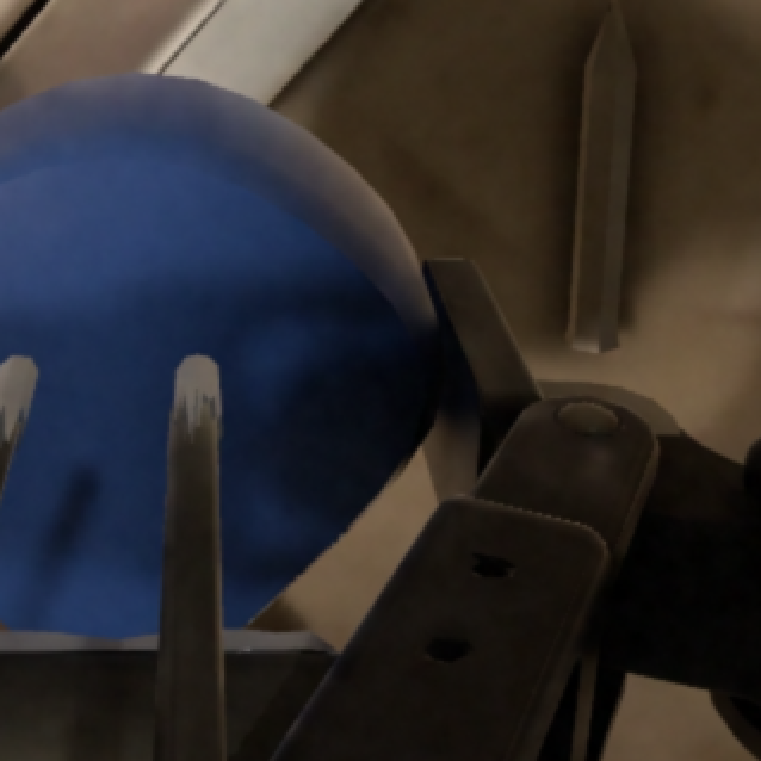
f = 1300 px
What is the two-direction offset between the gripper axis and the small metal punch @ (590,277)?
right: 78 mm, down: 25 mm
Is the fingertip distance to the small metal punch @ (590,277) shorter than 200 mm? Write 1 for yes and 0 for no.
1
